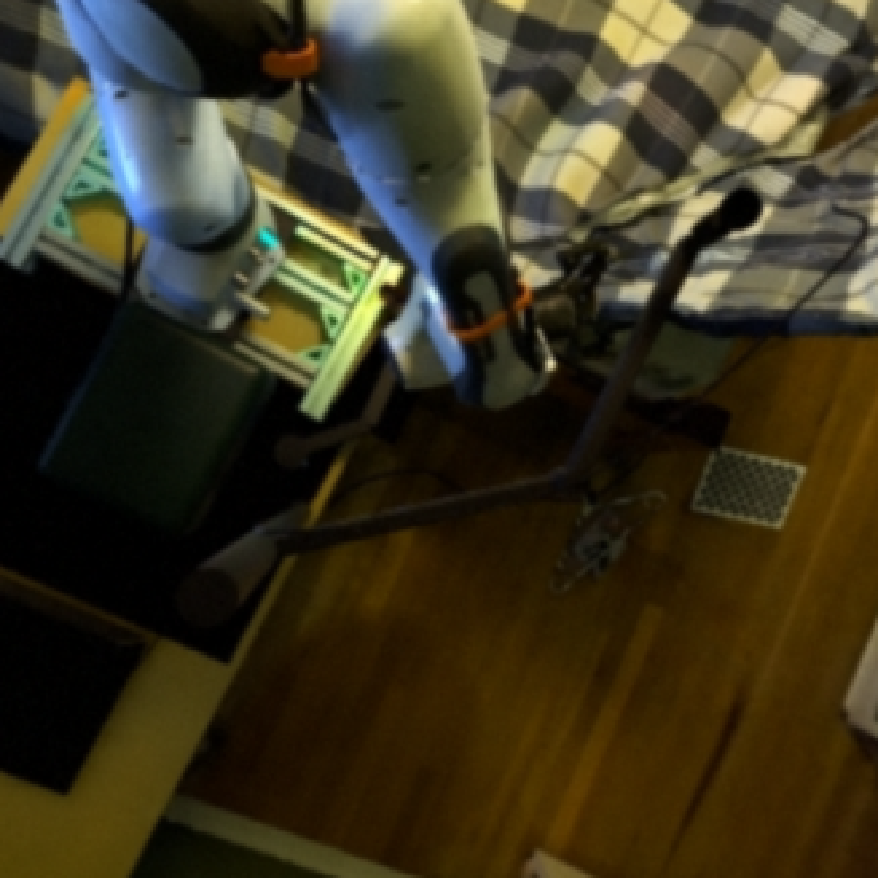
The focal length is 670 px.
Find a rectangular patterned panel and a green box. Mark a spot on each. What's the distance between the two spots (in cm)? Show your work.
Rectangular patterned panel: pixel (731, 479), depth ≈ 193.3 cm
Green box: pixel (162, 444), depth ≈ 89.9 cm
Difference across the image ≈ 115.9 cm
Depth difference = 193.3 - 89.9 = 103.4 cm
Distance = √(difference across the image² + depth difference²) = √(115.9² + 103.4²) = 155.3 cm
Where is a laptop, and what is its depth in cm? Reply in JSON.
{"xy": [1, 699], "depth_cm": 96.4}
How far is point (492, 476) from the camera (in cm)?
184.7
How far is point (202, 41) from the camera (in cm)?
34.5
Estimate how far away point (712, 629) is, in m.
1.974
